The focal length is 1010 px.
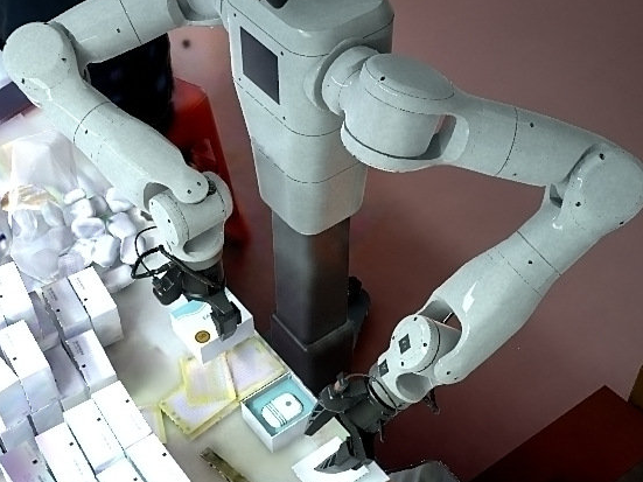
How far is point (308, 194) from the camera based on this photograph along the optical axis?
150.9 centimetres

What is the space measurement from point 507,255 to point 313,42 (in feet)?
1.229

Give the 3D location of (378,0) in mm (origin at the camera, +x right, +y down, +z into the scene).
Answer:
(75, -314, 1324)

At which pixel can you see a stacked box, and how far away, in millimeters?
(119, 407), 1421 millimeters

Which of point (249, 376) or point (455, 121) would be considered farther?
point (249, 376)

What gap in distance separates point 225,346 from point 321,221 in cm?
25.4

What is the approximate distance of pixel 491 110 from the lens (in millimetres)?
1268

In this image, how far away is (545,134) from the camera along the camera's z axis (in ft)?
4.174

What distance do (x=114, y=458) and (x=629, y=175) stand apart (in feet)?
2.537

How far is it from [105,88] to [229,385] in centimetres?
96.9

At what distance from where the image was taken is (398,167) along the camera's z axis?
1.266 meters

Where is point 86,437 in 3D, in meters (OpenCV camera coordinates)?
(-0.323, 0.270, 1.389)

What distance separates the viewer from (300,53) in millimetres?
1290

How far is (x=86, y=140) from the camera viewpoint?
1423 millimetres

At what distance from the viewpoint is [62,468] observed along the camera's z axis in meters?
1.356

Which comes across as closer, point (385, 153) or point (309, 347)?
point (385, 153)

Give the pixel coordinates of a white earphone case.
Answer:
[293, 409]

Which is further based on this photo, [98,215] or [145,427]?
[98,215]

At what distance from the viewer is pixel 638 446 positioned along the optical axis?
1.921 meters
